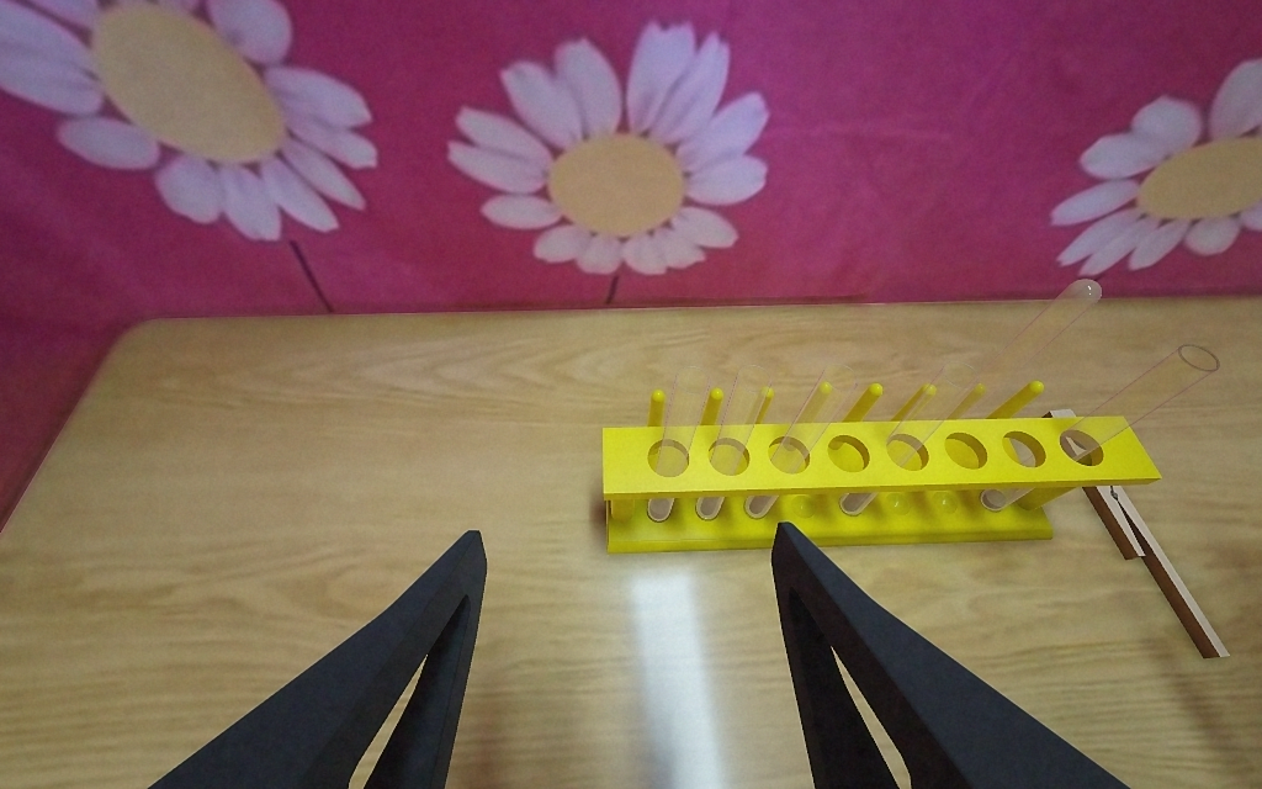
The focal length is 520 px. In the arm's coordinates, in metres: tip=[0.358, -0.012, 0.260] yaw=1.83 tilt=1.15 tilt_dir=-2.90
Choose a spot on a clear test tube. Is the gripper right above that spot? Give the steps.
Clear test tube: pixel (966, 379)
Going straight down, the gripper lands at: (622, 646)
Error right in the image ≈ 0.154 m
Error up in the image ≈ 0.093 m
Image right, in the arm's axes = (cos(yaw), sin(yaw)) = (cos(1.83), sin(1.83)) = (-0.256, 0.967)
Image up, in the arm's axes = (-sin(yaw), cos(yaw)) = (-0.967, -0.256)
Move = error right · image right + error up · image up = 0.154 · (-0.256, 0.967) + 0.093 · (-0.967, -0.256) = (-0.129, 0.125) m
Target = tip + move = (0.358, -0.012) + (-0.129, 0.125) = (0.229, 0.113) m
Distance to move = √((-0.129)² + 0.125²) = 0.180 m
Lined up (within 0.02 m)? 0.180 ≥ 0.02, so no
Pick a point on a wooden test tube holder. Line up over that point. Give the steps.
Wooden test tube holder: pixel (1111, 504)
Going straight down, the gripper lands at: (622, 646)
Error right in the image ≈ 0.327 m
Error up in the image ≈ 0.085 m
Image right, in the arm's axes = (cos(yaw), sin(yaw)) = (cos(1.83), sin(1.83)) = (-0.256, 0.967)
Image up, in the arm's axes = (-sin(yaw), cos(yaw)) = (-0.967, -0.256)
Move = error right · image right + error up · image up = 0.327 · (-0.256, 0.967) + 0.085 · (-0.967, -0.256) = (-0.166, 0.294) m
Target = tip + move = (0.358, -0.012) + (-0.166, 0.294) = (0.192, 0.282) m
Distance to move = √((-0.166)² + 0.294²) = 0.338 m
Lined up before the move (within 0.02 m)? 0.338 ≥ 0.02, so no
